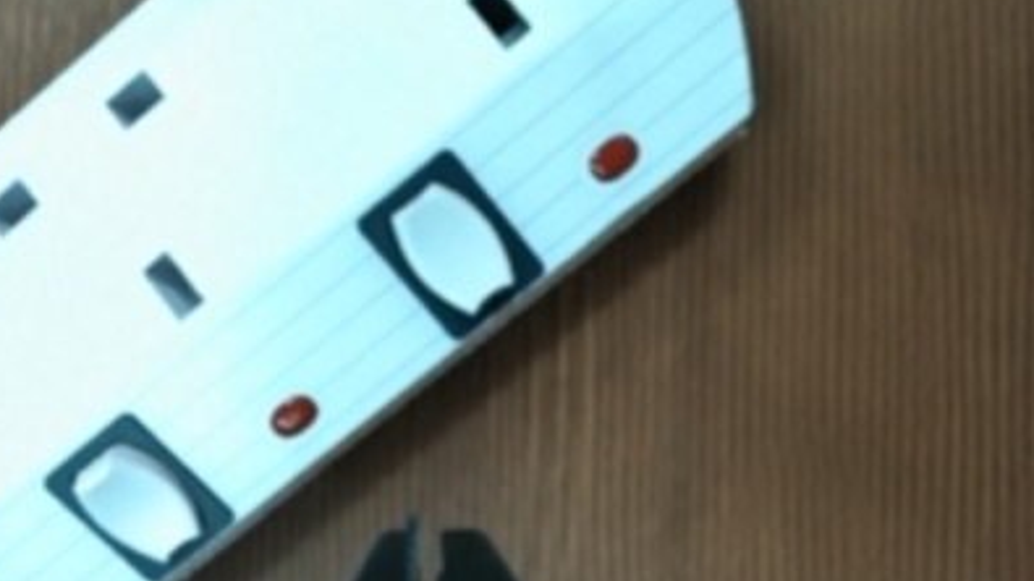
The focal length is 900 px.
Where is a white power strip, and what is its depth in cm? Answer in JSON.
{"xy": [325, 249], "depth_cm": 11.6}
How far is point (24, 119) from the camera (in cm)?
12.1
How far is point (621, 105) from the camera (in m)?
0.114
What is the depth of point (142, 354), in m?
0.118
